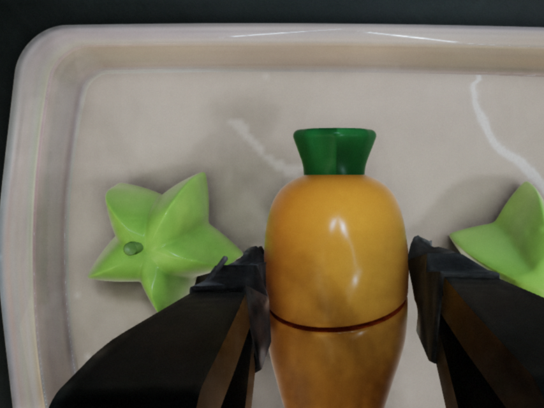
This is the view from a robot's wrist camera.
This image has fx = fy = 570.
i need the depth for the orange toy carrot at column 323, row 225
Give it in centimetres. Maybe 12.7 cm.
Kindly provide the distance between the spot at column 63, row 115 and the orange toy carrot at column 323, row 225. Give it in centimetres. About 11.1 cm apart.
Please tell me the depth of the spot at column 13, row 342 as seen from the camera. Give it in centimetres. Its depth is about 19.1 cm.
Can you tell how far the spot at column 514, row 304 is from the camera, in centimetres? Roughly 9.9 cm.
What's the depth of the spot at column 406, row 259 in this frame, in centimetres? Approximately 13.6 cm.
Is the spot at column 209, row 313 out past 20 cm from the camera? Nope.
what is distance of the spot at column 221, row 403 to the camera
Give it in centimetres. 9.1 cm or so.
